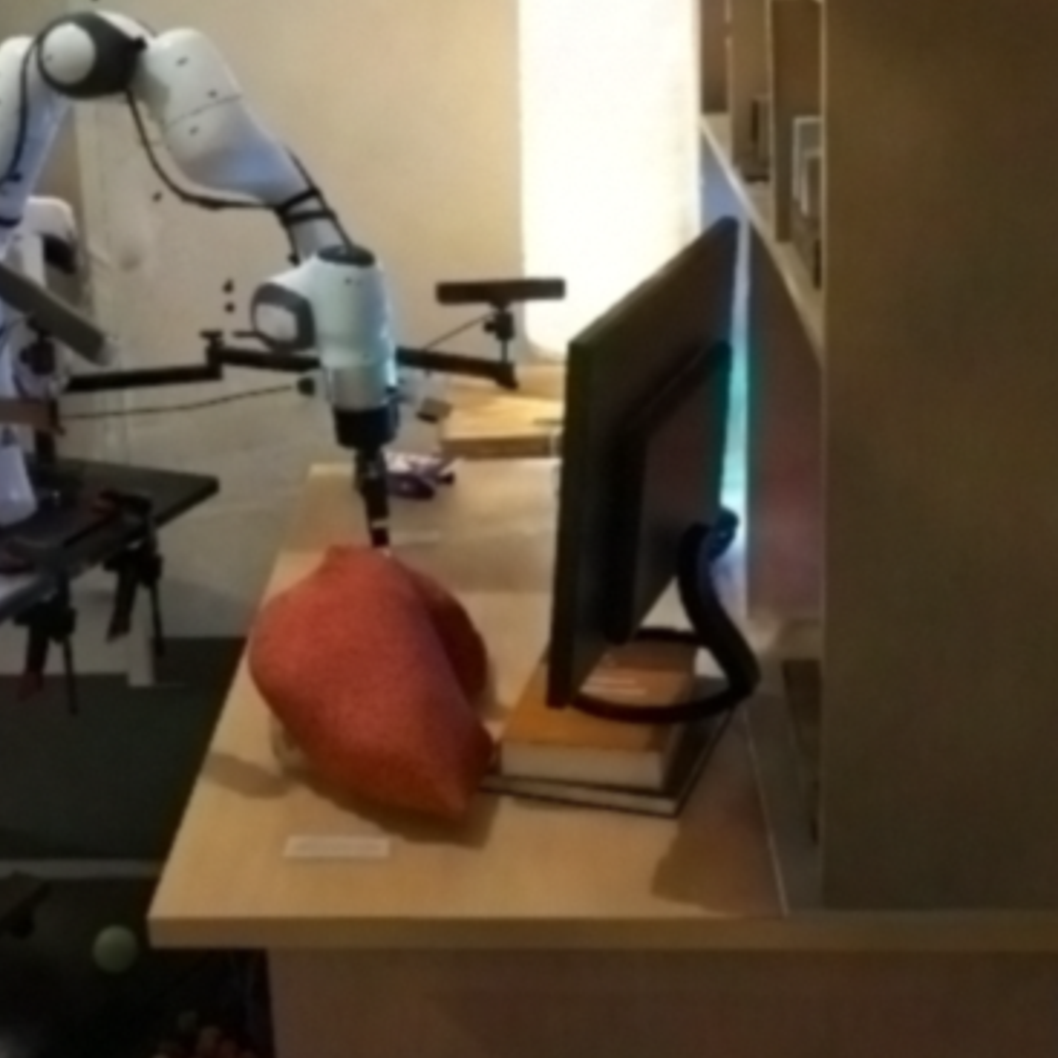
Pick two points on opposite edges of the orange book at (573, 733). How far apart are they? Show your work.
Physical span ≈ 16.5 cm
Endpoints: (516, 704), (668, 781)
Apparent span = sqrt((668 - 516)^2 + (781 - 704)^2) = 170 px
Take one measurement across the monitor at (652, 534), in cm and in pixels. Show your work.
Physical span ≈ 42.5 cm
Endpoints: (652, 274), (652, 723)
Apparent span = 723 - 274 = 449 px
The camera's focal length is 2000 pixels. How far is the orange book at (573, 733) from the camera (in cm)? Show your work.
Distance = focal length * physical span / apparent span = 2000 * 16.5 / 170 = 194.1 cm
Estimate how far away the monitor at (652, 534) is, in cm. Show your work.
Distance = focal length * physical span / apparent span = 2000 * 42.5 / 449 = 189.3 cm
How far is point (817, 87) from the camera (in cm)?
186.4
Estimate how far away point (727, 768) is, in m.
1.930
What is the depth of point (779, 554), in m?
2.220
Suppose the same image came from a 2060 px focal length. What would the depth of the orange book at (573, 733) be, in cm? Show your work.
Distance = focal length * physical span / apparent span = 2060 * 16.5 / 170 = 199.9 cm
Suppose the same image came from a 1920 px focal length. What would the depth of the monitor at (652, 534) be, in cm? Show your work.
Distance = focal length * physical span / apparent span = 1920 * 42.5 / 449 = 181.7 cm
